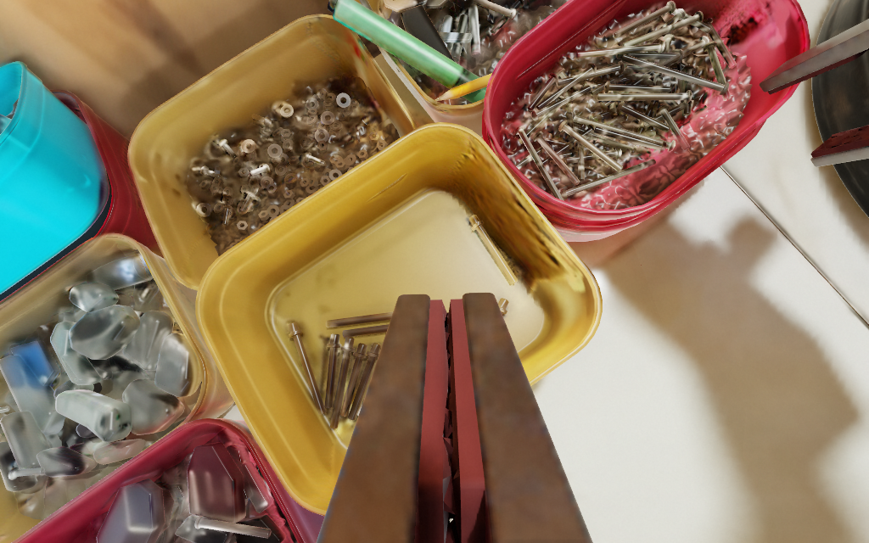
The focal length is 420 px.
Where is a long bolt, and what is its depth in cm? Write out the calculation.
Location: (368, 366)
Opposite edges: (350, 419), (376, 342)
Size in the image = sqrt((376 - 350)^2 + (419 - 342)^2) = 81 px
Physical size: about 5.3 cm
Distance = focal length * physical size / size in the image = 420 * 5.3 / 81 = 27.5 cm
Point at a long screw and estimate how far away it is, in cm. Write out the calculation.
Location: (641, 165)
Opposite edges: (561, 195), (653, 159)
Size in the image = sqrt((653 - 561)^2 + (195 - 159)^2) = 99 px
Physical size: about 6.4 cm
Distance = focal length * physical size / size in the image = 420 * 6.4 / 99 = 27.2 cm
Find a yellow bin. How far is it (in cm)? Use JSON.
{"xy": [263, 79], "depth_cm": 34.9}
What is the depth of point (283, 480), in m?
0.217
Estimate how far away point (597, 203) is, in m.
0.276
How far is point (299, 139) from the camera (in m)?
0.363
